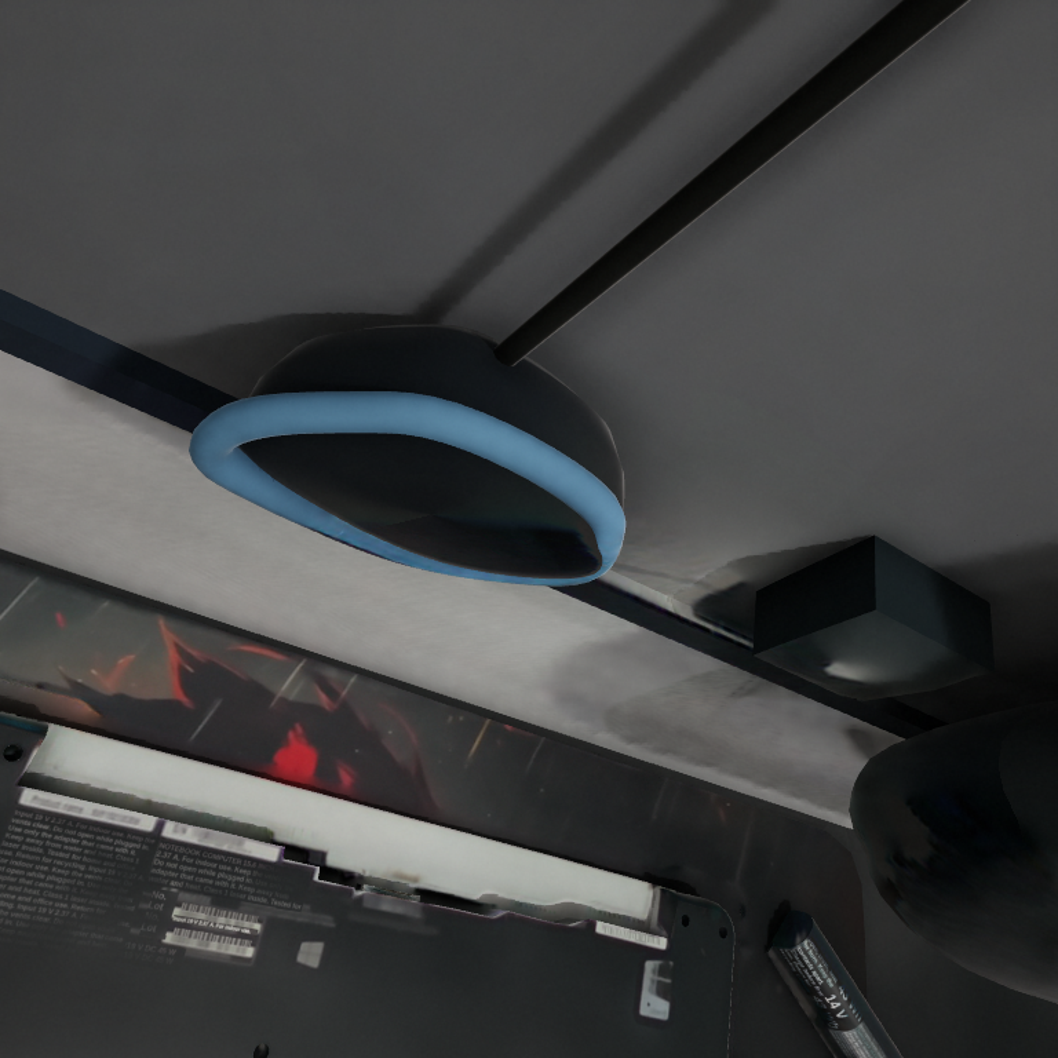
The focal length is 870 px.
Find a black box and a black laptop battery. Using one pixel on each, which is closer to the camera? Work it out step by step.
Black box: pixel (885, 635), depth ≈ 19.3 cm
Black laptop battery: pixel (835, 1017), depth ≈ 45.3 cm
Depths: 19.3 < 45.3
Answer: black box
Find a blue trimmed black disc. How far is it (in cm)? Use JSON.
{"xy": [310, 436], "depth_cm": 13.4}
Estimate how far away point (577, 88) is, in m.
0.108
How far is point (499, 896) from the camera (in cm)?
37.1
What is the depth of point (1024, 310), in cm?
12.8
